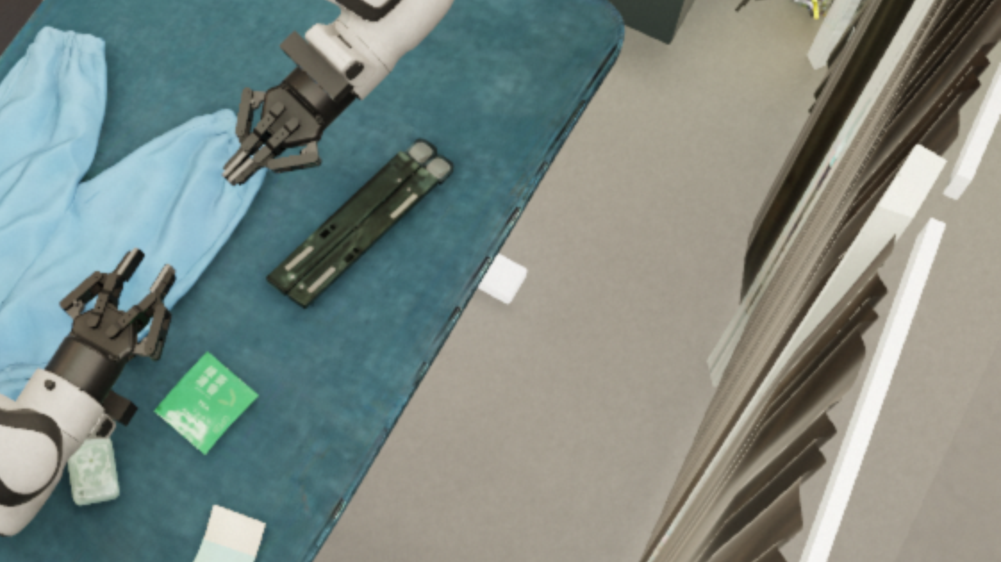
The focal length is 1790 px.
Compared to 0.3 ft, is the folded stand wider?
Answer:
No.
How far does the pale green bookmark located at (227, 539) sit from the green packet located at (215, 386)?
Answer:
The distance is about 0.6 ft.
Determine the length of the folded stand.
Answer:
0.9 ft.
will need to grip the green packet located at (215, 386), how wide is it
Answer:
It's about 0.3 ft across.
